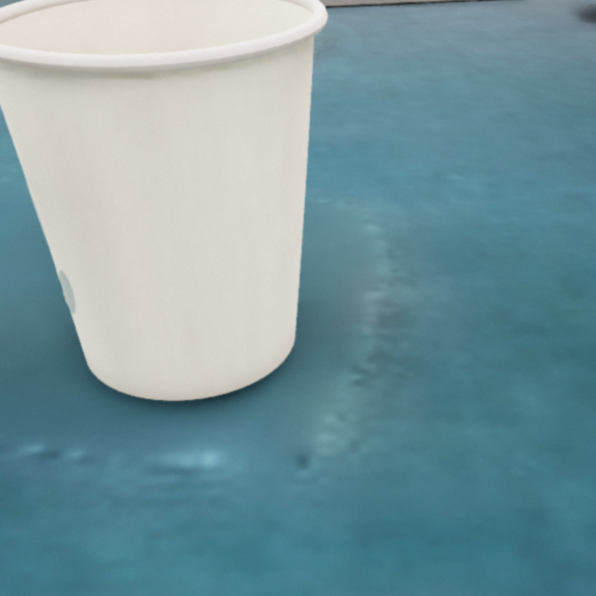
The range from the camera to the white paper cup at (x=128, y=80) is 6 inches.
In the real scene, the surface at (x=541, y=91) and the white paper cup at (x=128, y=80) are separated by 12 inches, point to point.
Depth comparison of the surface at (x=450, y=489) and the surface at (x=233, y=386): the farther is the surface at (x=233, y=386).
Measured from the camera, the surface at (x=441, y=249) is 10 inches away.
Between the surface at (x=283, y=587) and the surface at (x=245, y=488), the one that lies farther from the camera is the surface at (x=245, y=488).
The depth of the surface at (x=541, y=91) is 15 inches.
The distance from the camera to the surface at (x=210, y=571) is 6 inches.
